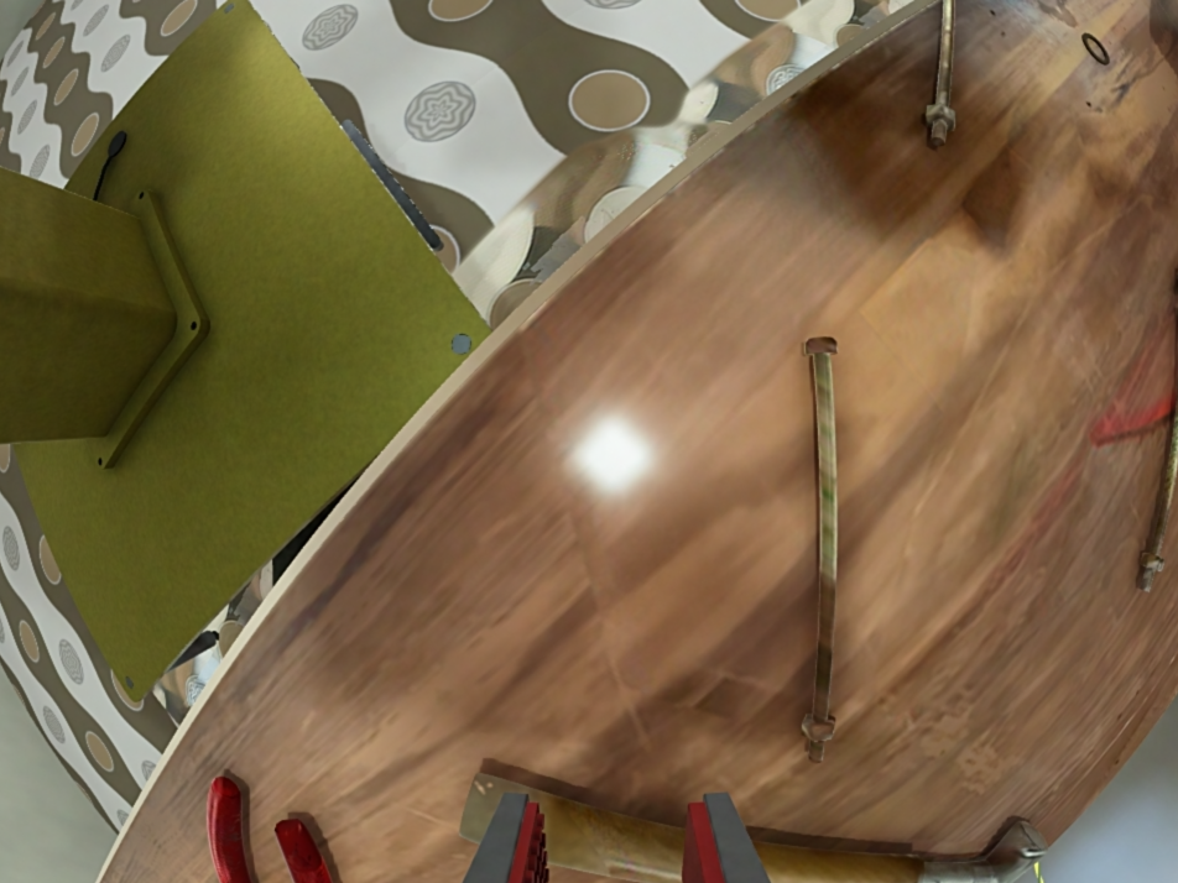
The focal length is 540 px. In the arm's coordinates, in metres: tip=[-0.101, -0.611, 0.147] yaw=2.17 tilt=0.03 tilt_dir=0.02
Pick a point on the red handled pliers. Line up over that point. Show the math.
Red handled pliers: pixel (222, 806)
Where the gripper would land: (618, 704)
Error right in the picture ≈ -0.149 m
Error up in the picture ≈ -0.059 m
Picture right, in the arm's axes = (cos(yaw), sin(yaw)) = (cos(2.17), sin(2.17)) = (-0.564, 0.826)
Picture up, in the arm's axes = (-sin(yaw), cos(yaw)) = (-0.826, -0.564)
Move = error right × picture right + error up × picture up = -0.149 × (-0.564, 0.826) + (-0.059) × (-0.826, -0.564) = (0.133, -0.090) m
New position = tip + move = (-0.101, -0.611) + (0.133, -0.090) = (0.032, -0.701) m
Distance to move = √(0.133² + (-0.090)²) = 0.161 m
Lined up already (within 0.02 m)? 0.161 ≥ 0.02, so no
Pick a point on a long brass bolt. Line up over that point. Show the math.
Long brass bolt: pixel (818, 720)
Where the gripper would land: (618, 704)
Error right in the picture ≈ 0.058 m
Error up in the picture ≈ -0.004 m
Picture right, in the arm's axes = (cos(yaw), sin(yaw)) = (cos(2.17), sin(2.17)) = (-0.564, 0.826)
Picture up, in the arm's axes = (-sin(yaw), cos(yaw)) = (-0.826, -0.564)
Move = error right × picture right + error up × picture up = 0.058 × (-0.564, 0.826) + (-0.004) × (-0.826, -0.564) = (-0.029, 0.050) m
New position = tip + move = (-0.101, -0.611) + (-0.029, 0.050) = (-0.130, -0.561) m
Distance to move = √((-0.029)² + 0.050²) = 0.058 m
Lined up already (within 0.02 m)? 0.058 ≥ 0.02, so no
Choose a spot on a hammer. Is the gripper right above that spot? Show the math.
Hammer: pixel (887, 881)
Where the gripper would land: (618, 704)
Error right in the picture ≈ 0.093 m
Error up in the picture ≈ -0.073 m
Picture right, in the arm's axes = (cos(yaw), sin(yaw)) = (cos(2.17), sin(2.17)) = (-0.564, 0.826)
Picture up, in the arm's axes = (-sin(yaw), cos(yaw)) = (-0.826, -0.564)
Move = error right × picture right + error up × picture up = 0.093 × (-0.564, 0.826) + (-0.073) × (-0.826, -0.564) = (0.008, 0.118) m
New position = tip + move = (-0.101, -0.611) + (0.008, 0.118) = (-0.093, -0.493) m
Distance to move = √(0.008² + 0.118²) = 0.118 m
Lined up (within 0.02 m)? 0.118 ≥ 0.02, so no
